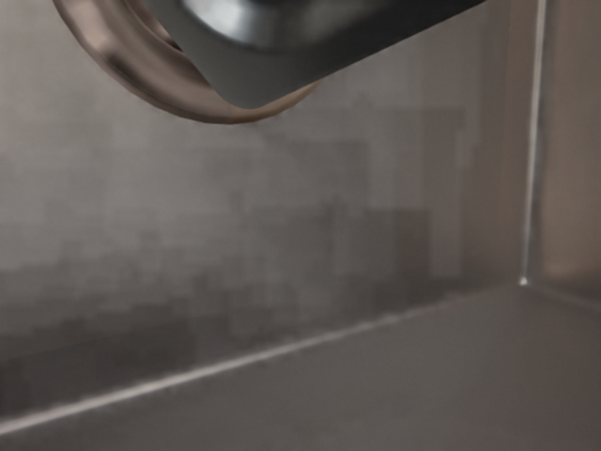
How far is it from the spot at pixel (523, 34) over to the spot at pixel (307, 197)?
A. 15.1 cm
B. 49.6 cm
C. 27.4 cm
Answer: A. 15.1 cm
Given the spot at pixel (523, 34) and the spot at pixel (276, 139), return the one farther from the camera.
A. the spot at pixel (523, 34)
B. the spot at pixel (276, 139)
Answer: A. the spot at pixel (523, 34)
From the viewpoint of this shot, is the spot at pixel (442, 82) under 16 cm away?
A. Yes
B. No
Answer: B. No
